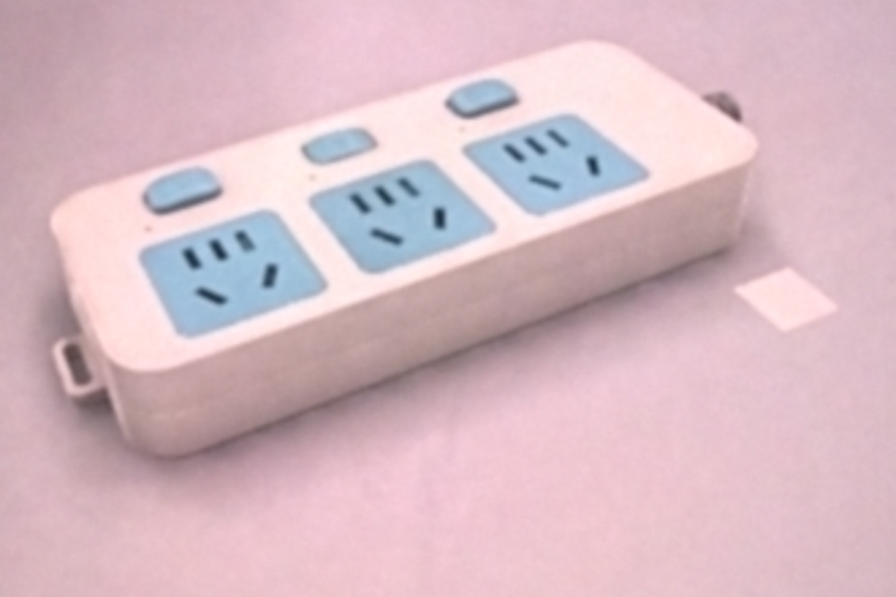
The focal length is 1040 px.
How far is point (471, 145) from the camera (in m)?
0.258
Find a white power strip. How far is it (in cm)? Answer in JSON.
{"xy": [329, 286], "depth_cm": 22.0}
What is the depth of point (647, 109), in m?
0.265
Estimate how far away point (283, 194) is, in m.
0.247
